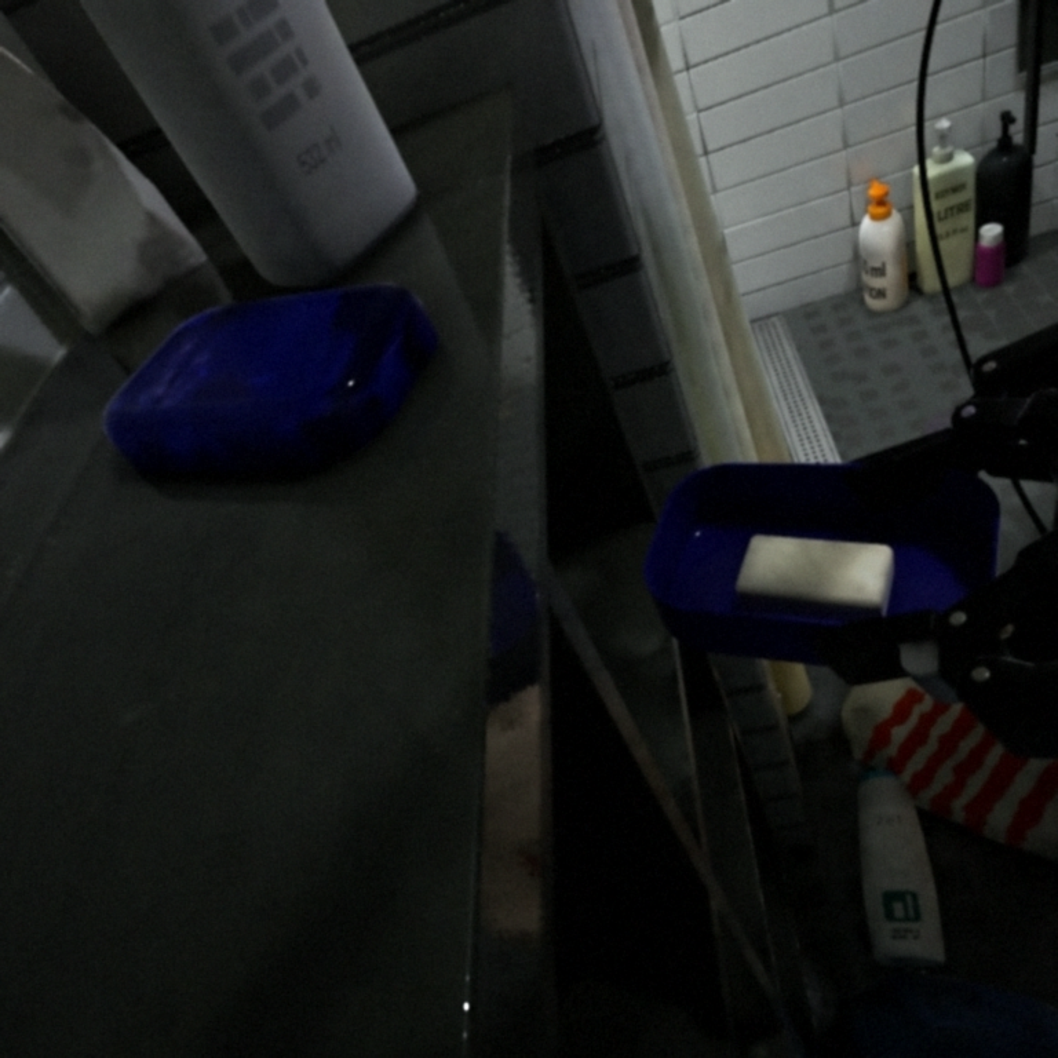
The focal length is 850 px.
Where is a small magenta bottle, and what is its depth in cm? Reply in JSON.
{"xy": [985, 259], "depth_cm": 151.4}
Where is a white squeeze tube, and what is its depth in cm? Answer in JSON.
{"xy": [903, 869], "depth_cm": 92.7}
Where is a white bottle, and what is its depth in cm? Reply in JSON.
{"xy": [267, 159], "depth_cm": 29.1}
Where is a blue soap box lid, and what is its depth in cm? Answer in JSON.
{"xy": [339, 398], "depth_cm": 23.3}
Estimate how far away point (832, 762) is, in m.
1.07
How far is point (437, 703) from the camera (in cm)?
17.2
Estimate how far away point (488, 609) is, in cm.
18.5
